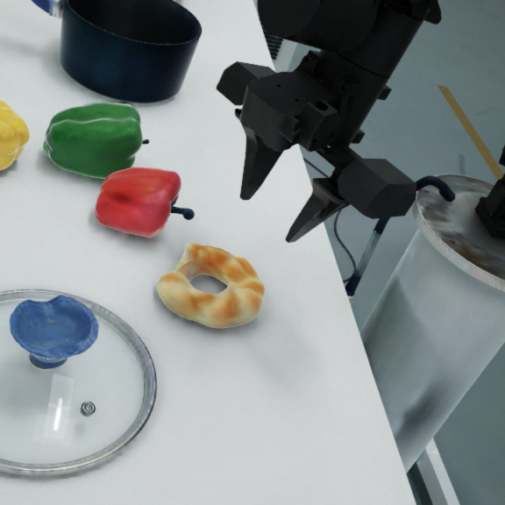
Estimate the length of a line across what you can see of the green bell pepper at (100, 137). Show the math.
Real size ~ 9.9 cm
Opposite edges: (49, 157), (140, 122)
Size in the image = sqrt((140 - 49)**2 + (157 - 122)**2) = 97 px
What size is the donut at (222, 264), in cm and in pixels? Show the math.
Real size ~ 8.6 cm
Opposite edges: (172, 270), (262, 307)
Size in the image = sqrt((262 - 172)**2 + (307 - 270)**2) = 97 px
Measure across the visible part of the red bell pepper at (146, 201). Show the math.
Real size ~ 8.8 cm
Opposite edges: (100, 192), (193, 210)
Size in the image = sqrt((193 - 100)**2 + (210 - 192)**2) = 95 px
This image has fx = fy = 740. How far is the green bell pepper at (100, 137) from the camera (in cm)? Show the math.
Distance = focal length * real size / size in the image = 740 * 9.9 / 97 = 75.5 cm
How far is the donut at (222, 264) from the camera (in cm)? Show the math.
Distance = focal length * real size / size in the image = 740 * 8.6 / 97 = 65.6 cm
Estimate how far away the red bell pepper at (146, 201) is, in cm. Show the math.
Distance = focal length * real size / size in the image = 740 * 8.8 / 95 = 68.5 cm
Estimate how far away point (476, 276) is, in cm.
89.2
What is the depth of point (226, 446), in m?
0.555
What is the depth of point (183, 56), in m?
0.893
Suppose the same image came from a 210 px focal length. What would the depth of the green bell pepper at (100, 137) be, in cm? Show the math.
Distance = focal length * real size / size in the image = 210 * 9.9 / 97 = 21.4 cm
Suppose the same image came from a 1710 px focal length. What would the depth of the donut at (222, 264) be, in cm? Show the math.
Distance = focal length * real size / size in the image = 1710 * 8.6 / 97 = 151.6 cm
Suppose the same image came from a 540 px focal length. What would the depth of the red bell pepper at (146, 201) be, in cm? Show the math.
Distance = focal length * real size / size in the image = 540 * 8.8 / 95 = 50.0 cm
